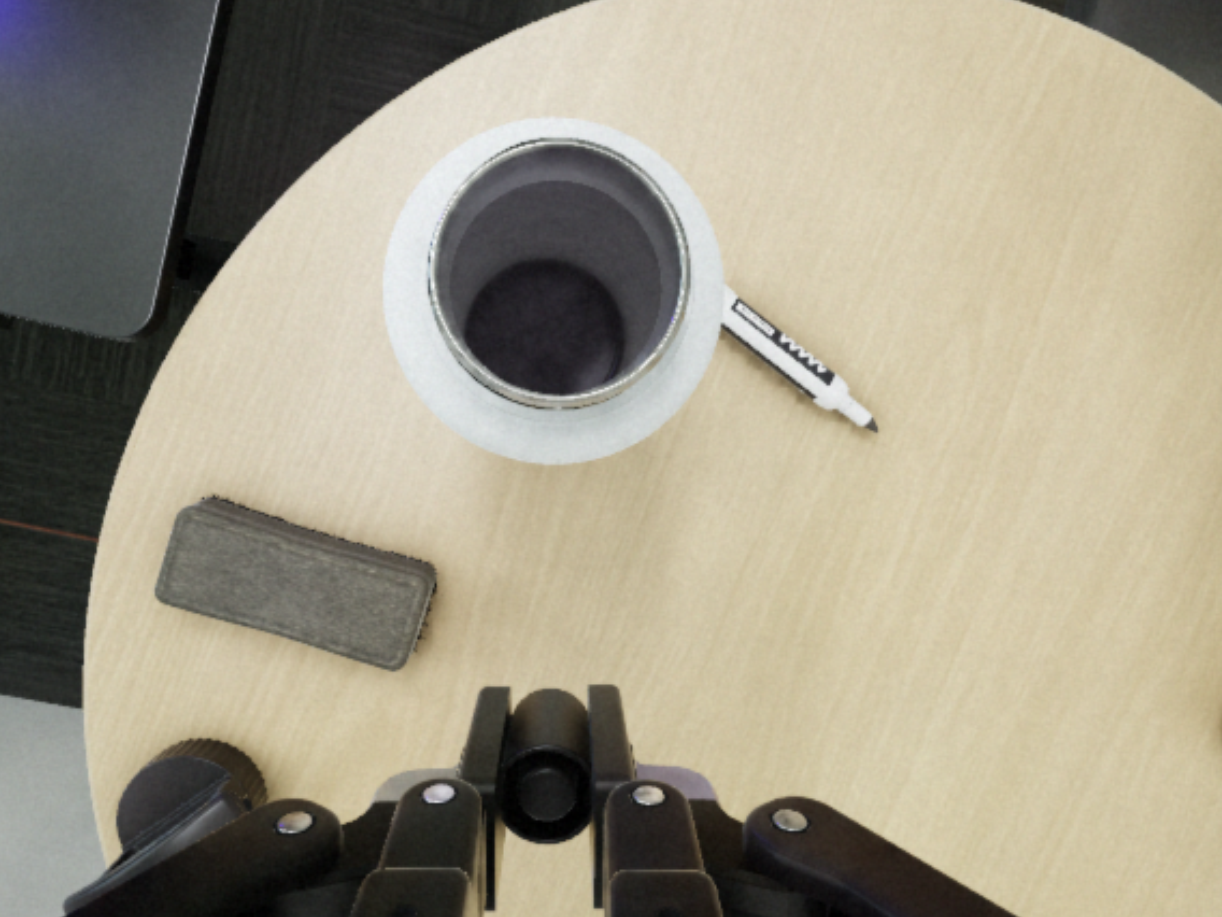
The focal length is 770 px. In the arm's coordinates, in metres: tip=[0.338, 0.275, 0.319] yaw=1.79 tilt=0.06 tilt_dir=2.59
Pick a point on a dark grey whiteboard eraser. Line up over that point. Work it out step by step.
Dark grey whiteboard eraser: at (362, 601)
Where the gripper would land: (538, 523)
Error right in the image: about -0.086 m
Error up in the image: about -0.033 m
Image right, in the arm's axes = (cos(yaw), sin(yaw)) = (cos(1.79), sin(1.79)) = (-0.217, 0.976)
Image up, in the arm's axes = (-sin(yaw), cos(yaw)) = (-0.976, -0.217)
Move = error right * image right + error up * image up = -0.086 * (-0.217, 0.976) + (-0.033) * (-0.976, -0.217) = (0.051, -0.077) m
New position = tip + move = (0.338, 0.275) + (0.051, -0.077) = (0.389, 0.198) m
Length of the move = sqrt(0.051^2 + (-0.077)^2) = 0.092 m
Lined up before moving (within 0.02 m)? 0.092 >= 0.02, so no
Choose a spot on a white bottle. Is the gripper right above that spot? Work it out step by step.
White bottle: at (588, 323)
Where the gripper would land: (538, 523)
Error right in the image: about 0.025 m
Error up in the image: about 0.103 m
Image right, in the arm's axes = (cos(yaw), sin(yaw)) = (cos(1.79), sin(1.79)) = (-0.217, 0.976)
Image up, in the arm's axes = (-sin(yaw), cos(yaw)) = (-0.976, -0.217)
Move = error right * image right + error up * image up = 0.025 * (-0.217, 0.976) + 0.103 * (-0.976, -0.217) = (-0.106, 0.002) m
New position = tip + move = (0.338, 0.275) + (-0.106, 0.002) = (0.232, 0.277) m
Length of the move = sqrt((-0.106)^2 + 0.002^2) = 0.106 m
Lined up (within 0.02 m)? 0.106 >= 0.02, so no
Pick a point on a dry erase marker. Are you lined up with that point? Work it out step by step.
Dry erase marker: at (747, 332)
Where the gripper would land: (538, 523)
Error right in the image: about 0.104 m
Error up in the image: about 0.099 m
Image right, in the arm's axes = (cos(yaw), sin(yaw)) = (cos(1.79), sin(1.79)) = (-0.217, 0.976)
Image up, in the arm's axes = (-sin(yaw), cos(yaw)) = (-0.976, -0.217)
Move = error right * image right + error up * image up = 0.104 * (-0.217, 0.976) + 0.099 * (-0.976, -0.217) = (-0.119, 0.080) m
New position = tip + move = (0.338, 0.275) + (-0.119, 0.080) = (0.219, 0.355) m
Length of the move = sqrt((-0.119)^2 + 0.080^2) = 0.143 m
Lined up (within 0.02 m)? 0.143 >= 0.02, so no
